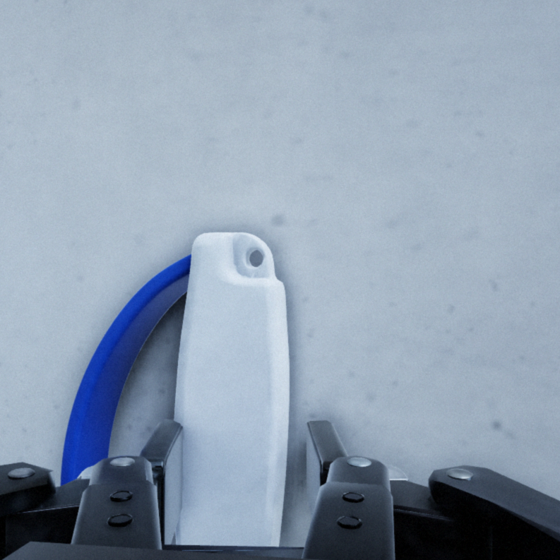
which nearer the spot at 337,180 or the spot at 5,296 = spot at 337,180
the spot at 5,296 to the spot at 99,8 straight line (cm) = 10
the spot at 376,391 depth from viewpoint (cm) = 17
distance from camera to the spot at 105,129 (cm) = 19
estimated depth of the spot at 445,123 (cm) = 16
